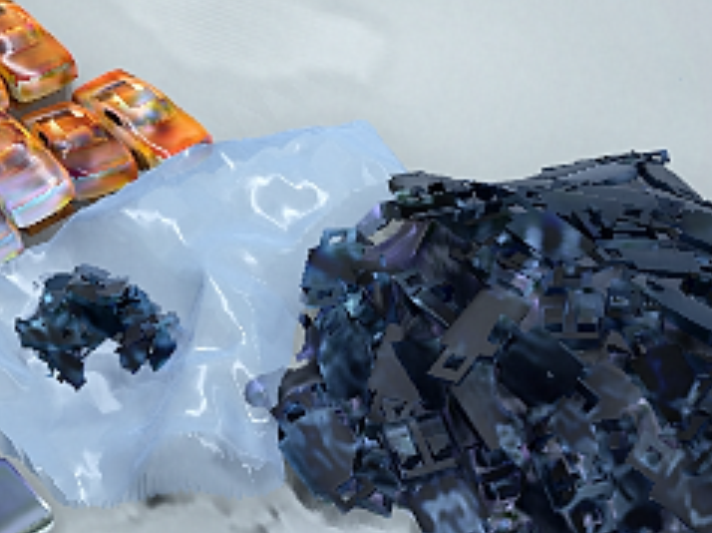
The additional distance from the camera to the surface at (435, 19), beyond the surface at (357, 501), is 44 centimetres.
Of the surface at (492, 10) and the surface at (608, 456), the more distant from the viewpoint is the surface at (492, 10).
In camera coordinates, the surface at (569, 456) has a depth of 156 centimetres.
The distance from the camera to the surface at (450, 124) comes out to 194 centimetres.
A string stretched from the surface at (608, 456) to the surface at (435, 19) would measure 60 centimetres.
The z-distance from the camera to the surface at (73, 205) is 191 centimetres.
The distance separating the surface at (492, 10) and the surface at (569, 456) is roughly 59 centimetres.
